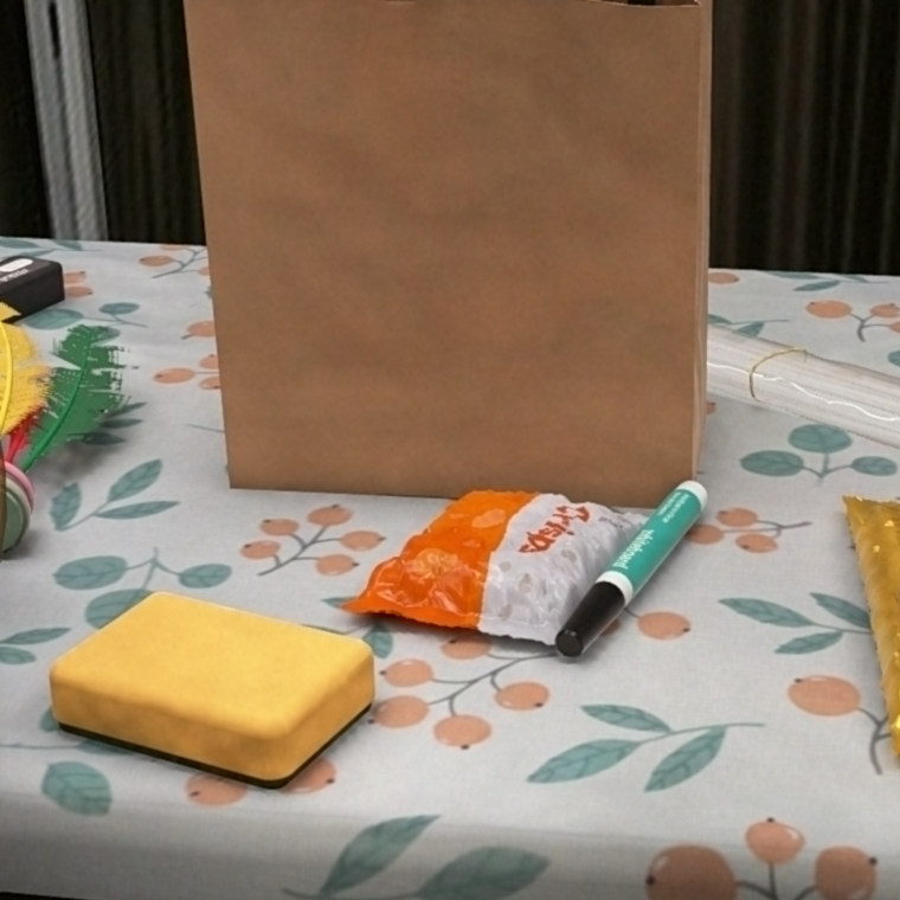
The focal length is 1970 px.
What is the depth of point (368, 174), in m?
0.844
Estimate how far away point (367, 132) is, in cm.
83.8
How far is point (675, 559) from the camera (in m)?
0.835
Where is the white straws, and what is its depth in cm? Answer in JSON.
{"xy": [797, 378], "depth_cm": 97.3}
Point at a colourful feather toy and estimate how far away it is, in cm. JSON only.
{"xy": [76, 398], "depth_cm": 92.1}
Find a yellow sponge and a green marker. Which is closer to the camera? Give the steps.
Yellow sponge: at (242, 718), depth ~ 66.3 cm
Green marker: at (643, 565), depth ~ 80.0 cm
Comparison: 66.3 < 80.0
Closer: yellow sponge
